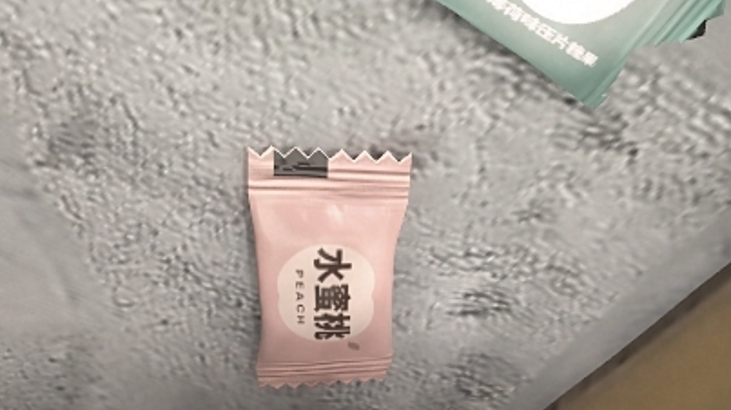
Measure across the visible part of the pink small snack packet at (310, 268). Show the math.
True size ≈ 2.0 cm
Opposite edges: (255, 268), (393, 268)
Size in pixels = 393 - 255 = 138 px
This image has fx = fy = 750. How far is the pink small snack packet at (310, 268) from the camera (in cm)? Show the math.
Distance = focal length × true size / size in pixels = 750 × 2.0 / 138 = 10.9 cm
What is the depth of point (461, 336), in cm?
12.6
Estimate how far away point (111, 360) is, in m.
0.13
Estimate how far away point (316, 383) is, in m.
0.13
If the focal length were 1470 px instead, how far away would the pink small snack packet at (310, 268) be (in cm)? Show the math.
Distance = focal length × true size / size in pixels = 1470 × 2.0 / 138 = 21.3 cm
